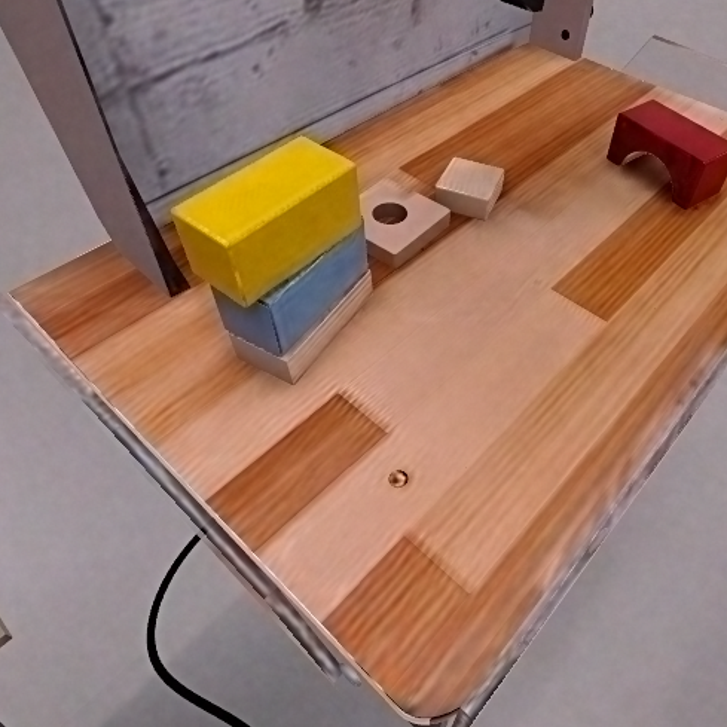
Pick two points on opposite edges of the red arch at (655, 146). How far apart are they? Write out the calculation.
Real size ≈ 6.7 cm
Endpoints: (615, 124), (723, 184)
Size in the image = √((723 − 615)² + (184 − 124)²) = 124 px
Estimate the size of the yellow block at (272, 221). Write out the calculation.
Real size ≈ 6.6 cm
Endpoints: (191, 267), (356, 175)
Size in the image = √((356 − 191)² + (267 − 175)²) = 189 px
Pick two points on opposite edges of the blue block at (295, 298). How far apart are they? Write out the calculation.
Real size ≈ 6.5 cm
Endpoints: (226, 329), (367, 266)
Size in the image = √((367 − 226)² + (329 − 266)²) = 154 px
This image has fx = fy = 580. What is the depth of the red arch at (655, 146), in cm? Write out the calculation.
Depth = focal length × real size / size in the image = 580 × 6.7 / 124 = 31.3 cm
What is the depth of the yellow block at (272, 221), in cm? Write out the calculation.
Depth = focal length × real size / size in the image = 580 × 6.6 / 189 = 20.3 cm
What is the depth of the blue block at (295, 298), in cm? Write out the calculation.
Depth = focal length × real size / size in the image = 580 × 6.5 / 154 = 24.5 cm
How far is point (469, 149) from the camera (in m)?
0.350
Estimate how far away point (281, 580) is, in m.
0.188
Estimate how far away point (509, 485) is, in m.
0.212
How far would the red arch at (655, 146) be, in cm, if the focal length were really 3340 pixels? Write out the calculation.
Depth = focal length × real size / size in the image = 3340 × 6.7 / 124 = 180.5 cm
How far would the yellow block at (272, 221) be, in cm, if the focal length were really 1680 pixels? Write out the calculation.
Depth = focal length × real size / size in the image = 1680 × 6.6 / 189 = 58.7 cm
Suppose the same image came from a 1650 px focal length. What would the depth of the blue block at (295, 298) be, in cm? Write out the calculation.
Depth = focal length × real size / size in the image = 1650 × 6.5 / 154 = 69.6 cm
